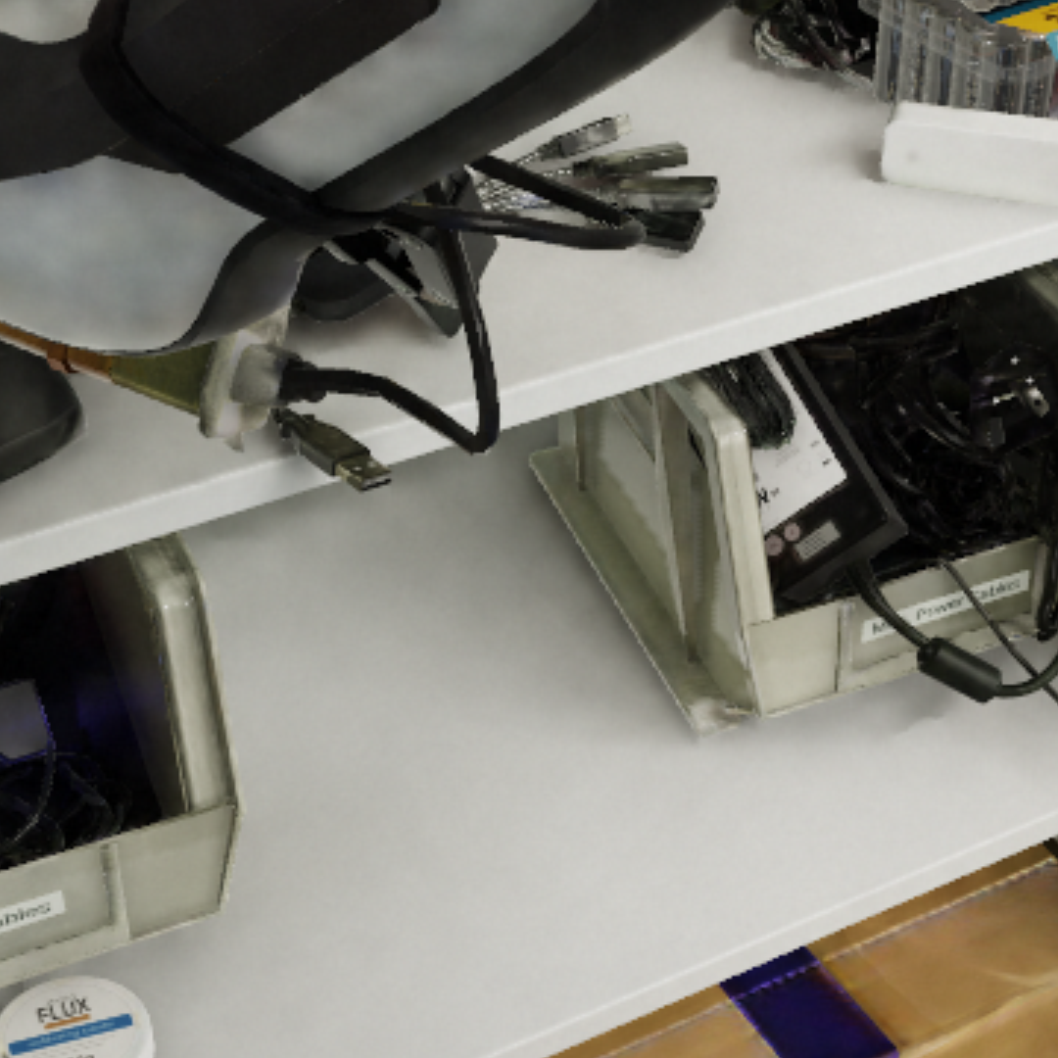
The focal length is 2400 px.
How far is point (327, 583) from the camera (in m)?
1.179
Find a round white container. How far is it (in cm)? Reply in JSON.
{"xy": [101, 1021], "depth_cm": 91.6}
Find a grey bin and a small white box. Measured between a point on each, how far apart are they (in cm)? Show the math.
Grey bin: pixel (677, 577), depth: about 109.8 cm
Small white box: pixel (974, 168), depth: about 86.5 cm
Gap across the image: about 19.7 cm
Depth gap = 109.8 - 86.5 = 23.3 cm
Straight-line distance = sqrt(gap across the image^2 + depth gap^2) = sqrt(19.7^2 + 23.3^2) = 30.5 cm
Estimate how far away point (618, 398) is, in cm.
114.3
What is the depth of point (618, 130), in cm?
88.0
